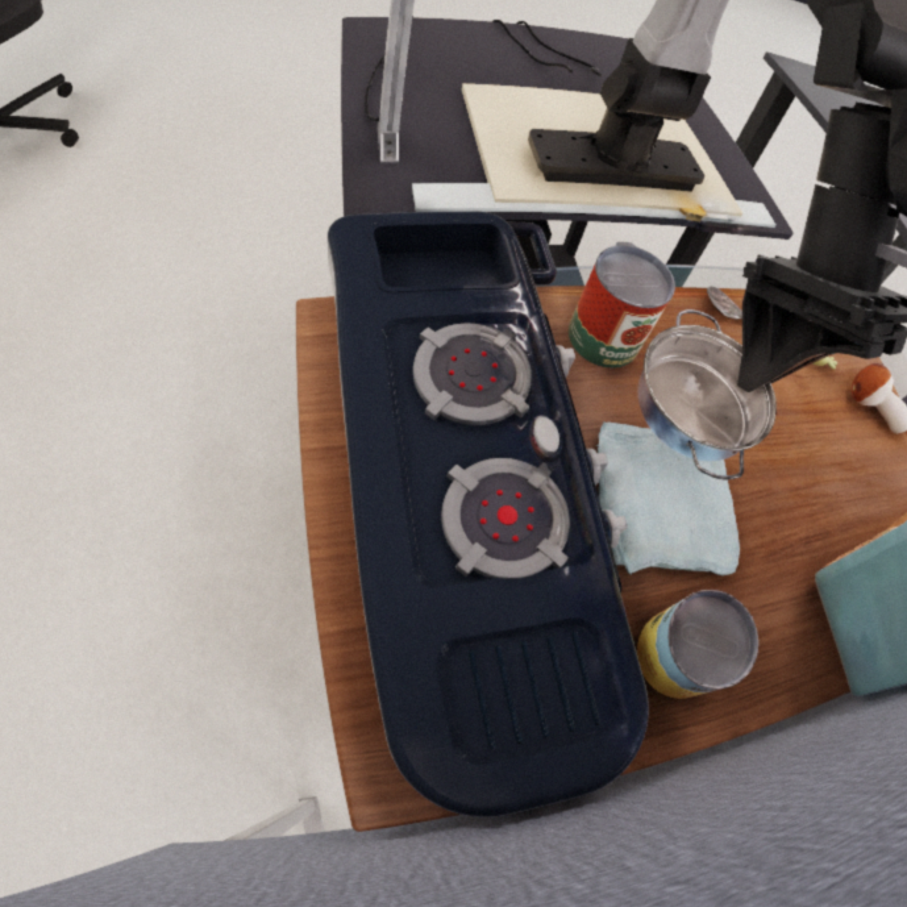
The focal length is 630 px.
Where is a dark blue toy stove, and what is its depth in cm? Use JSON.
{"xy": [465, 319], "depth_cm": 46.2}
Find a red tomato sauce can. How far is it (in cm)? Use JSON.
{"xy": [616, 290], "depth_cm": 46.5}
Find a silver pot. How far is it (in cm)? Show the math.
Location: (703, 423)
Edges: (649, 343), (755, 444)
Apparent size = sqrt((755 - 649)^2 + (444 - 343)^2) = 146 px
Real size ≈ 9.8 cm
Depth = focal length * real size / apparent size = 630 * 9.8 / 146 = 42.3 cm
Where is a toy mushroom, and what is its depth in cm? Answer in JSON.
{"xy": [876, 386], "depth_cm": 55.0}
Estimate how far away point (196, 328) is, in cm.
120.8
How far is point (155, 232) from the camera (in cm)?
130.1
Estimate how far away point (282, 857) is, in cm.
28.6
